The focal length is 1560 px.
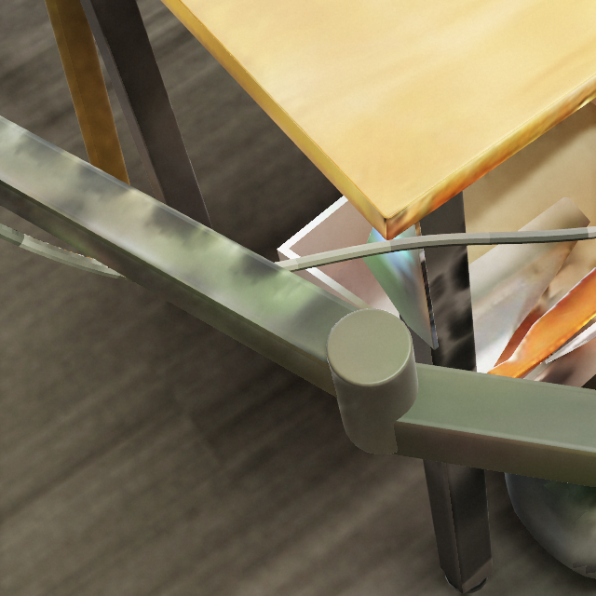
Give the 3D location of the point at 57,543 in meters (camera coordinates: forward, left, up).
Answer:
(1.646, 0.253, -0.258)

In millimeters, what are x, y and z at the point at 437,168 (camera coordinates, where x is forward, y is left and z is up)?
(876, -78, 73)

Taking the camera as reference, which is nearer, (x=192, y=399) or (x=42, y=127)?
(x=192, y=399)

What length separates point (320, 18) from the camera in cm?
94.2

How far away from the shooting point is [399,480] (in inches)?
64.17

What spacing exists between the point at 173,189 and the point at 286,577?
0.417 meters

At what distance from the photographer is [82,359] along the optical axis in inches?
69.10

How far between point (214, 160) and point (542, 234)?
1.323 metres

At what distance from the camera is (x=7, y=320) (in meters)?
1.795

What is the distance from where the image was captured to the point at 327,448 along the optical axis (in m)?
1.659

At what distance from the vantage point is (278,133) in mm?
1877

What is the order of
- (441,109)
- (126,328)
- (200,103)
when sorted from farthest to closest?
(200,103), (126,328), (441,109)

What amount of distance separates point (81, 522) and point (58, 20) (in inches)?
20.59

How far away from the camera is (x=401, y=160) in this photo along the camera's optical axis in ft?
2.892

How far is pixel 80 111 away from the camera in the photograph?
1657 millimetres

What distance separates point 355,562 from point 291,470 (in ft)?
0.406

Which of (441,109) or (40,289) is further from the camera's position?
(40,289)

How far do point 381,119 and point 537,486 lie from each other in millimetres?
618

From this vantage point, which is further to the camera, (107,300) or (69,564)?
(107,300)

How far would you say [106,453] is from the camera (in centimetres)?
169.2

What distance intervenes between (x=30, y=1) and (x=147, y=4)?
0.522 feet

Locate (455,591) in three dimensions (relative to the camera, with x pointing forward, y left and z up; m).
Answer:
(1.561, -0.158, -0.293)

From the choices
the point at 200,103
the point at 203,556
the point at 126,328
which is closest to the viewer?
the point at 203,556
